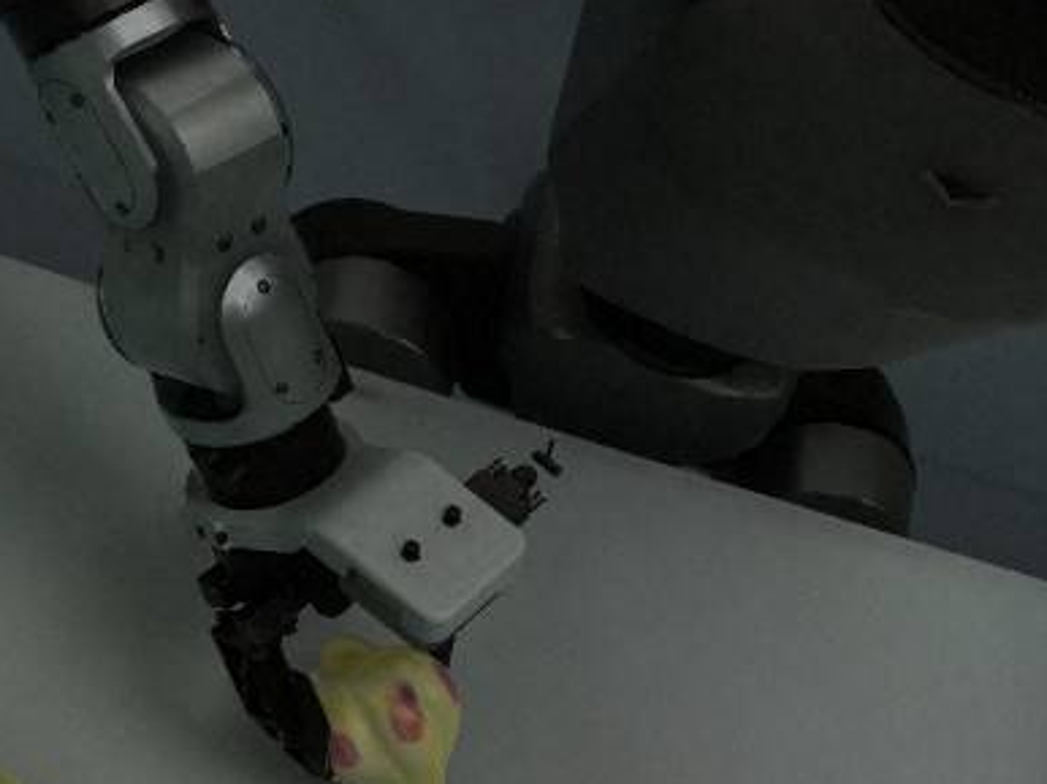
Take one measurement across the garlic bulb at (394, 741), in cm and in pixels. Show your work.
Actual span: about 4.6 cm
Edge pixels: (330, 741), (452, 741)
Apparent span = 452 - 330 = 122 px
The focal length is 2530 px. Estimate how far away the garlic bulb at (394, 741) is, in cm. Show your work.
Depth = focal length * actual span / apparent span = 2530 * 4.6 / 122 = 95.4 cm
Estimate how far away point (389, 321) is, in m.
1.088
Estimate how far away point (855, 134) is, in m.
0.794
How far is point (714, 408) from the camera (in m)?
1.109
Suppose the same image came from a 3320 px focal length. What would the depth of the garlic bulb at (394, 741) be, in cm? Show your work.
Depth = focal length * actual span / apparent span = 3320 * 4.6 / 122 = 125.2 cm
